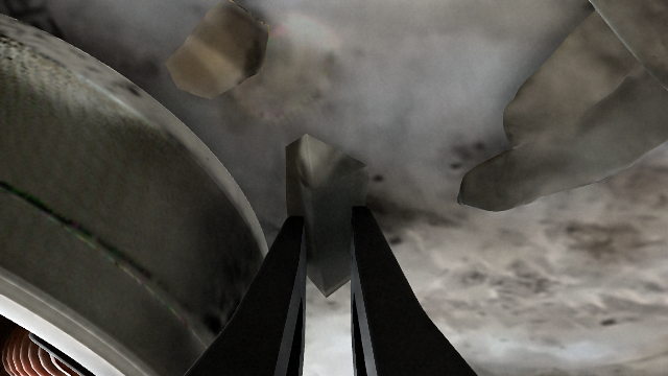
Prompt: Find the distance between pixel (166, 163) and the camera.
A) 1.5 inches
B) 3.3 inches
C) 0.3 inches
D) 0.7 inches
Response: B

Prompt: From where this photo was taken, how far away is pixel (85, 68)?
A) 3.3 inches
B) 6.4 inches
Response: A

Prompt: Estimate, in the real 3D scene, the distance from pixel (85, 68) to the tan scrap located at (227, 62).
Response: 0.8 inches.

Prompt: Pixel (627, 147) closer than 3.8 inches to the lens?
A) Yes
B) No
Response: A

Prompt: Estimate the camera's range to the tan scrap located at (227, 62).
A) 1.6 inches
B) 3.4 inches
Response: B

